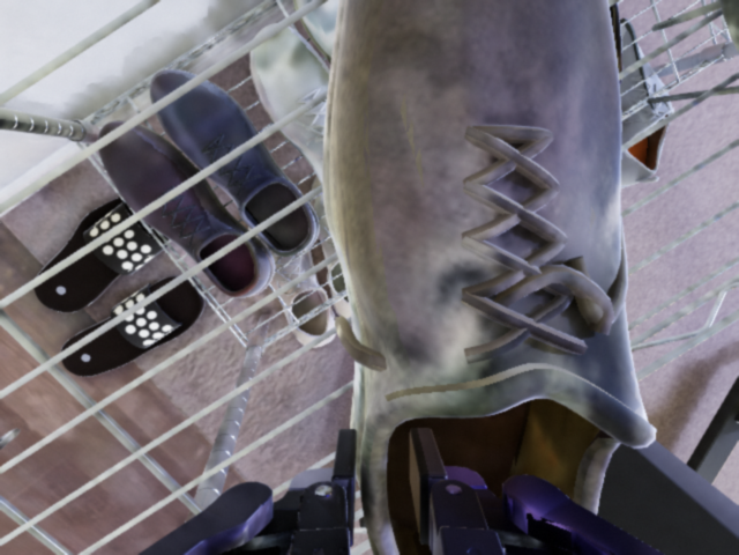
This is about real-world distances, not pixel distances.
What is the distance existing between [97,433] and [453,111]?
0.976m

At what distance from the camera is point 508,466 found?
7.23 inches

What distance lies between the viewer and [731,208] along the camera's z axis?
20.6 cm

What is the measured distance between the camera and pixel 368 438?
0.117 m

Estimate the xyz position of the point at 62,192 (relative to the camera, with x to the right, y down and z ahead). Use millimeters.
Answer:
(-526, -146, 683)

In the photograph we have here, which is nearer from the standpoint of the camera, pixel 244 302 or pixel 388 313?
pixel 388 313

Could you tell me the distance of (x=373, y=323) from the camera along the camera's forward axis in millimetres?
117

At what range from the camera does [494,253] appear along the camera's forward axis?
9.6 cm

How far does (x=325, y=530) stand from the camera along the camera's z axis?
8.6cm

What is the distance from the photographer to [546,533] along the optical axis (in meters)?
0.091

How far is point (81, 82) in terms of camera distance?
1.592 feet

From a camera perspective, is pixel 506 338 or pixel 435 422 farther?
pixel 435 422

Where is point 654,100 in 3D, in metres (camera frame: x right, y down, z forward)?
(0.197, -0.122, 0.275)

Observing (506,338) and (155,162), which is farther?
(155,162)

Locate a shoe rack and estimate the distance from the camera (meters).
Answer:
(258, 342), 0.645 meters

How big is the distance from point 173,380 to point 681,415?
1210 mm

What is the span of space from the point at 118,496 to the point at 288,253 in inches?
28.82

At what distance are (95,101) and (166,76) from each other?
0.139 meters
